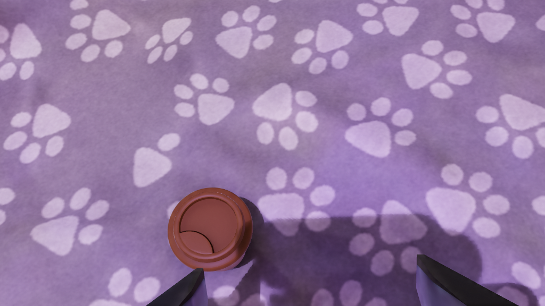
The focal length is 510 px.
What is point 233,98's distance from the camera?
0.865ft

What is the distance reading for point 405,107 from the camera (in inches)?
10.09

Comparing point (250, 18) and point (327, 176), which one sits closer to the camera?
point (327, 176)

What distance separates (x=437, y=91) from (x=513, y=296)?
10.5 centimetres

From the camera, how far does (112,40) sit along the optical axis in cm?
29.0

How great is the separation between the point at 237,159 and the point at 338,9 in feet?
0.355

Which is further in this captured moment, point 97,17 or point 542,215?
point 97,17

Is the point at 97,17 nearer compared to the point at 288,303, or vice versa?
the point at 288,303

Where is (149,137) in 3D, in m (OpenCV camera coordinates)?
(-0.063, -0.008, 0.262)

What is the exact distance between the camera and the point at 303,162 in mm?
247

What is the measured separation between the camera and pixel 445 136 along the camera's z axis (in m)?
0.246

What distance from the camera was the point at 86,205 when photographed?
247 mm

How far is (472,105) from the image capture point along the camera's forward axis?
25.4 cm

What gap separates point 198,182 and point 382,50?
0.121 meters

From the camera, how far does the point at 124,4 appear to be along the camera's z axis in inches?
11.81

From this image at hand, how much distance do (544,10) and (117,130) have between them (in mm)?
238

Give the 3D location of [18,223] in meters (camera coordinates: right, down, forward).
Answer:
(-0.120, 0.033, 0.240)
